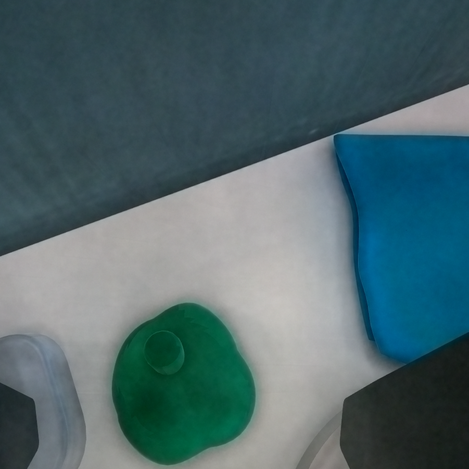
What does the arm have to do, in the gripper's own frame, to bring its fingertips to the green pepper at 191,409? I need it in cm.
0.1 cm to the left; 2.4 cm down; 3.9 cm forward

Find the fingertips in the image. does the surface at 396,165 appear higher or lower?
higher

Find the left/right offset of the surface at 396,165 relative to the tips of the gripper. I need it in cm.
8.7 cm to the right

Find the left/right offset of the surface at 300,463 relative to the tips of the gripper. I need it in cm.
3.8 cm to the right

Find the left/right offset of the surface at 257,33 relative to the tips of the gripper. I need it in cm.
2.1 cm to the right

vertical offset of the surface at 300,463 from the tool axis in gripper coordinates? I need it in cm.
5.4 cm down

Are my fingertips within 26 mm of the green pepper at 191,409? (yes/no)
no

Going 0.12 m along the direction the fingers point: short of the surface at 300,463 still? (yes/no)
no

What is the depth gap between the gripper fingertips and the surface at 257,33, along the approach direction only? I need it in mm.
~72 mm

